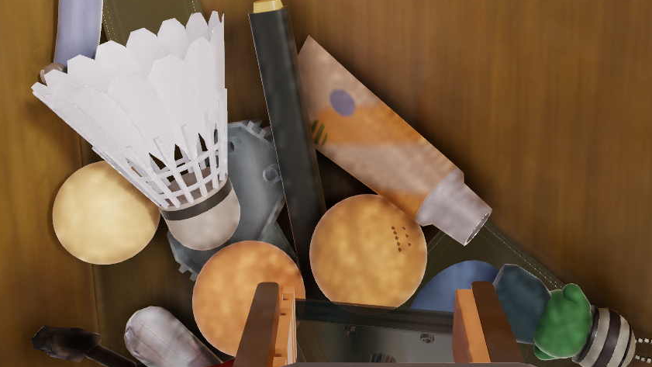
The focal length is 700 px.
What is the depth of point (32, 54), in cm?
26.0
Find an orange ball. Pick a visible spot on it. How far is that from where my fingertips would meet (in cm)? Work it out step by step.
Where the fingertips would meet: at (374, 318), depth: about 13.3 cm
Orange ball: at (374, 233), depth: about 21.3 cm
Forward = object depth - fingertip depth = 21.3 - 13.3 = 8.0 cm
Right of the fingertips: about 0.3 cm
Down from the fingertips: about 0.1 cm
Total distance = sqrt(forward^2 + right^2 + down^2) = sqrt(8.0^2 + 0.3^2 + 0.1^2) = 8.0 cm
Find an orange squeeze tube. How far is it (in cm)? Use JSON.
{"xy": [398, 158], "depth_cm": 21.9}
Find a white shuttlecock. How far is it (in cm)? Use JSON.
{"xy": [153, 103], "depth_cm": 20.5}
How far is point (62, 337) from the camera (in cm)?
26.3
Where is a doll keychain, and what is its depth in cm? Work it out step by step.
Position in the image: (545, 313)
Opposite edges: (494, 280), (626, 366)
Apparent size = sqrt((626 - 494)^2 + (366 - 280)^2) = 158 px
True size: about 4.5 cm
Depth = focal length * true size / apparent size = 700 * 4.5 / 158 = 19.9 cm
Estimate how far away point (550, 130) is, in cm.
22.0
